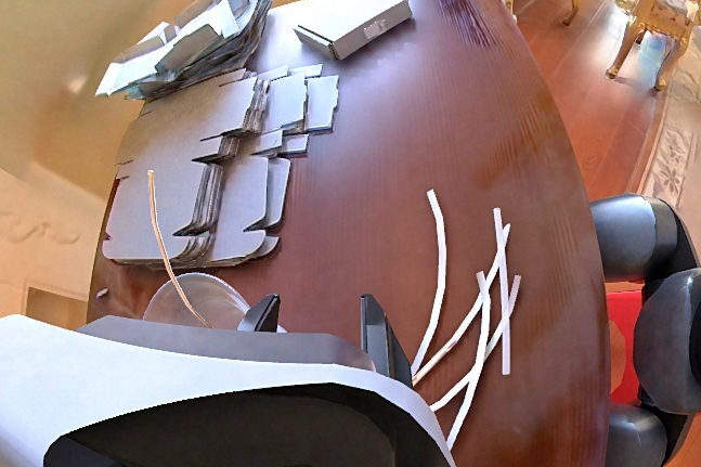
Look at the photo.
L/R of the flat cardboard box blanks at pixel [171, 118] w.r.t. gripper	left
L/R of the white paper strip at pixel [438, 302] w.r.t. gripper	right
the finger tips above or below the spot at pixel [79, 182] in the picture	below
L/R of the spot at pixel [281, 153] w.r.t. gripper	left
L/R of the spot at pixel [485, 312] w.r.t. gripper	right
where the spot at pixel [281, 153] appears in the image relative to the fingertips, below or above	above
